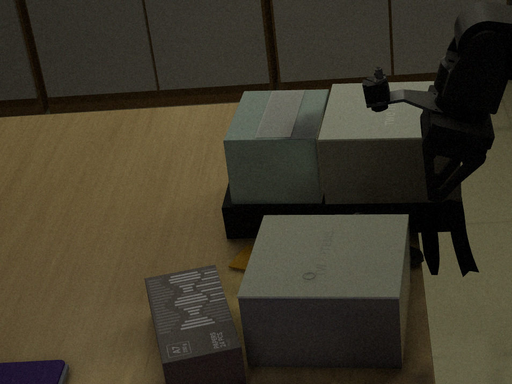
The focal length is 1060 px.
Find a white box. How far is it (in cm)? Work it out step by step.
Position in the image: (358, 314)
Edge pixels: (239, 288), (409, 291)
Apparent span = √((409 - 239)² + (291 - 288)²) = 170 px
Actual span ≈ 21.1 cm
Depth = focal length × actual span / apparent span = 1060 × 21.1 / 170 = 131.6 cm
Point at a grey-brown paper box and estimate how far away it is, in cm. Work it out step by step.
Position in the image: (178, 313)
Edge pixels: (156, 340), (233, 324)
Apparent span = √((233 - 156)² + (340 - 324)²) = 79 px
Actual span ≈ 9.3 cm
Depth = focal length × actual span / apparent span = 1060 × 9.3 / 79 = 124.8 cm
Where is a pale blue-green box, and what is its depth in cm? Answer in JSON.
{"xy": [250, 176], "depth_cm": 149.6}
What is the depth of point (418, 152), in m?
1.444
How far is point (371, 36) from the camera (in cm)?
361.0
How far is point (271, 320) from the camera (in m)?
1.252
